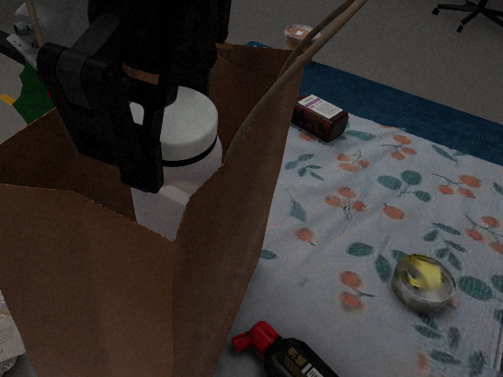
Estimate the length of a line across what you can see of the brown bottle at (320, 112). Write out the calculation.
True size ≈ 6.2 cm
Edge pixels: (310, 134), (326, 101)
Apparent size = √((326 - 310)² + (134 - 101)²) = 37 px
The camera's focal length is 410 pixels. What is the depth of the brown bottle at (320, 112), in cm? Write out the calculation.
Depth = focal length × true size / apparent size = 410 × 6.2 / 37 = 68.7 cm
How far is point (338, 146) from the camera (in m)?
0.66
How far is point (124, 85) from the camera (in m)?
0.15
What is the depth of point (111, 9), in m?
0.15
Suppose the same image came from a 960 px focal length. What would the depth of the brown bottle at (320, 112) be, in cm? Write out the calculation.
Depth = focal length × true size / apparent size = 960 × 6.2 / 37 = 160.9 cm
